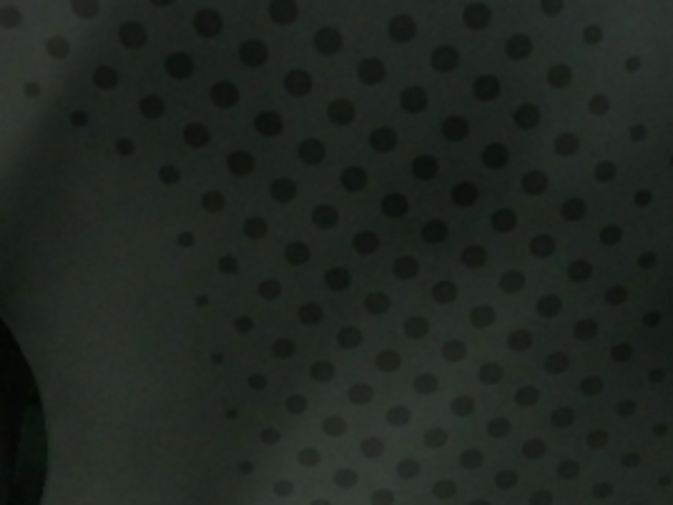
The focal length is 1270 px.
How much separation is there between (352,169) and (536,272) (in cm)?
2.0

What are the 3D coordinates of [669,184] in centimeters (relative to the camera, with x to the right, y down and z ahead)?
(3.1, -0.6, 11.6)

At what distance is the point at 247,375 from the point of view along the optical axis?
125 millimetres

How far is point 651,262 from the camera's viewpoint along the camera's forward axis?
120mm

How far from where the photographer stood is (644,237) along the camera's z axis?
0.389 ft

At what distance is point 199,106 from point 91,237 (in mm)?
17

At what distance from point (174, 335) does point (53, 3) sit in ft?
0.11

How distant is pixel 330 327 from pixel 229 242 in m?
0.01

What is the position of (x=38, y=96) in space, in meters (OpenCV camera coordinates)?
(-0.026, -0.014, 0.113)

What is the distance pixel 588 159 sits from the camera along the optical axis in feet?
0.38

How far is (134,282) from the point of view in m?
0.12

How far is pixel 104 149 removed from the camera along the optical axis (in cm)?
11.5

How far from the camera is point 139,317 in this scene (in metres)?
0.12

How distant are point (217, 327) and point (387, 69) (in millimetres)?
30

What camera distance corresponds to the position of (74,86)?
112 mm

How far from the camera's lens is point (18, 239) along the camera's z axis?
0.12 metres

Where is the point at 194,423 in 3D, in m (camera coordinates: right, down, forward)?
(-0.014, 0.017, 0.128)
